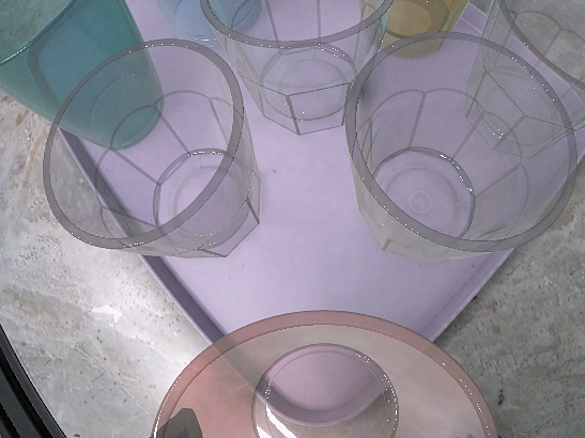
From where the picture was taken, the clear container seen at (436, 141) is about 19 centimeters away.
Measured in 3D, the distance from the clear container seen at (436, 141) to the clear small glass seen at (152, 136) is 15 centimeters.
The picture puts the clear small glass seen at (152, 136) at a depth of 19 centimeters.
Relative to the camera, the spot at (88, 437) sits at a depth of 19 centimeters.
